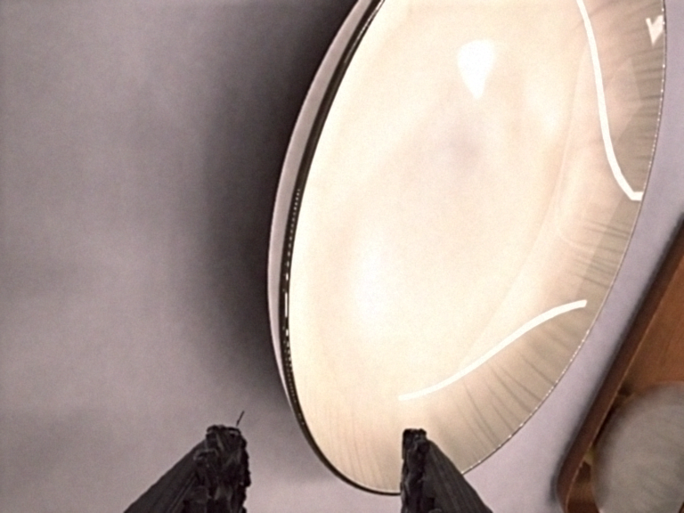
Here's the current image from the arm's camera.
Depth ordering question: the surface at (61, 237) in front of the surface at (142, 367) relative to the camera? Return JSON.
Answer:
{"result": true}
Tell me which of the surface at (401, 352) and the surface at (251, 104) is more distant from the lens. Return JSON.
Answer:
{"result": "surface at (401, 352)"}
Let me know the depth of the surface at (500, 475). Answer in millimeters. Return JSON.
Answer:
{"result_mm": 317}
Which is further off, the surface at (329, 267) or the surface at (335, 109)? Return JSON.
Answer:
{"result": "surface at (329, 267)"}
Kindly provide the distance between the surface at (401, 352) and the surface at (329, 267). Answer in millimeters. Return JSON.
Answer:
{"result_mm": 53}
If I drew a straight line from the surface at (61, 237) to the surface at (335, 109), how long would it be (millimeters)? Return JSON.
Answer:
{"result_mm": 63}
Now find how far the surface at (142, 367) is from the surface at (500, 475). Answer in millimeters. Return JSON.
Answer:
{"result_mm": 236}
